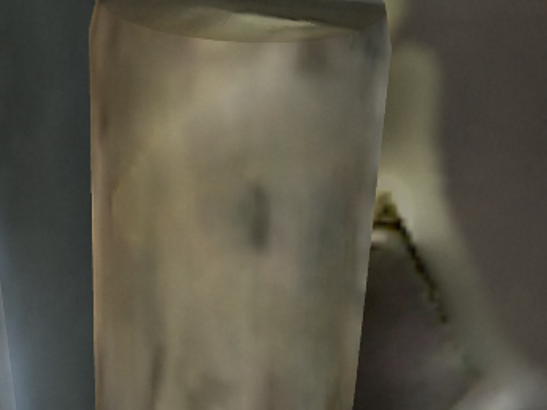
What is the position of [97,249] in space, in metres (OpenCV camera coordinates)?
(-0.020, 0.005, 0.143)

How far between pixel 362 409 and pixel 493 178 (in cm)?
4.2

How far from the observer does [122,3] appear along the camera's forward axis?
13.2 cm

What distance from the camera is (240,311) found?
0.135 meters

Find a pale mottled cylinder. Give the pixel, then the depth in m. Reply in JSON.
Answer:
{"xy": [208, 219], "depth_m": 0.130}

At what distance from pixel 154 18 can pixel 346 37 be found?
0.065 ft

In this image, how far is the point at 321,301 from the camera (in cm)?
13.8

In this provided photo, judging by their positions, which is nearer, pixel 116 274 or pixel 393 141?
pixel 116 274

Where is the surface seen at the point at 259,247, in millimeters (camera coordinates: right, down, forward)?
(-2, 4, 132)

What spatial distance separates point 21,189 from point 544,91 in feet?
0.243

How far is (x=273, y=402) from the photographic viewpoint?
0.141 meters

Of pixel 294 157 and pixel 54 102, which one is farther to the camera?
pixel 54 102

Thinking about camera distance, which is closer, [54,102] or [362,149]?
[362,149]

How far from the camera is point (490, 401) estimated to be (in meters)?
0.187

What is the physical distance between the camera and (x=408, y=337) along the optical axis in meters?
0.187

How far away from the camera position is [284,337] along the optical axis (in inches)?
5.42

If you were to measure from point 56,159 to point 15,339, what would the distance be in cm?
2.8

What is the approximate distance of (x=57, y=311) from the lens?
19.3 cm
